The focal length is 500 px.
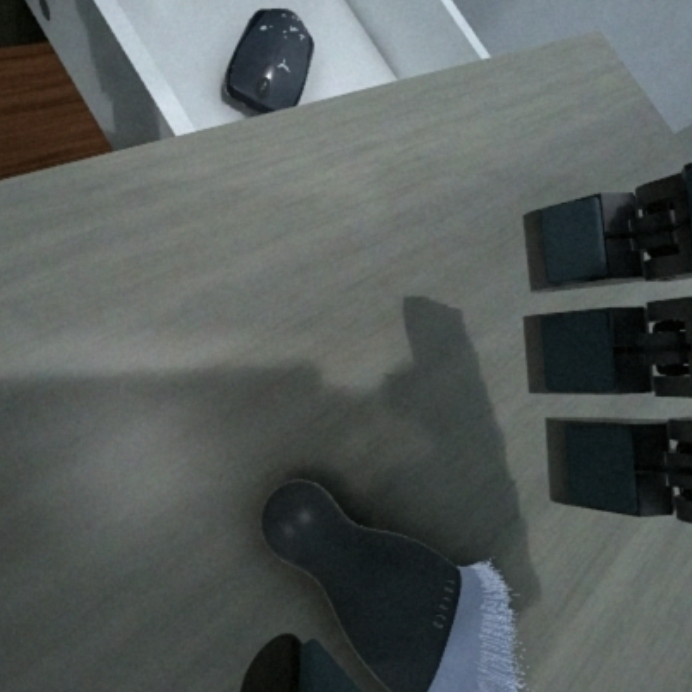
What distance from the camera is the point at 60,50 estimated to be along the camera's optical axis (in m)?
0.294

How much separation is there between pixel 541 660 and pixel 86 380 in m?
0.186

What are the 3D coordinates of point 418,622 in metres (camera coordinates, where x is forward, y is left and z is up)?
(0.157, -0.019, -0.083)

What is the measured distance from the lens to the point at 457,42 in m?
0.391

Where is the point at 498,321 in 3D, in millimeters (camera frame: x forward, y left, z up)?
(236, -66, 12)

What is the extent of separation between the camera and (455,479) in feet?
0.648

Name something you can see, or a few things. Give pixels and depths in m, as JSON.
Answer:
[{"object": "computer mouse", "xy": [277, 62], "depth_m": 0.337}, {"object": "brush", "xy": [419, 610], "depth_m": 0.158}]

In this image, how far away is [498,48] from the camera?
1.085 metres

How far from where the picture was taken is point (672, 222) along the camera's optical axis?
0.468ft

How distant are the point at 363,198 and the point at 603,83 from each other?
24.6 centimetres

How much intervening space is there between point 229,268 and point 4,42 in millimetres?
312

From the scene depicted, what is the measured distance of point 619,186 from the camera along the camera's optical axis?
32.3 cm

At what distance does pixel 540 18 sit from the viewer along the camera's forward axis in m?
1.007

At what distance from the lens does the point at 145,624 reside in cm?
13.3
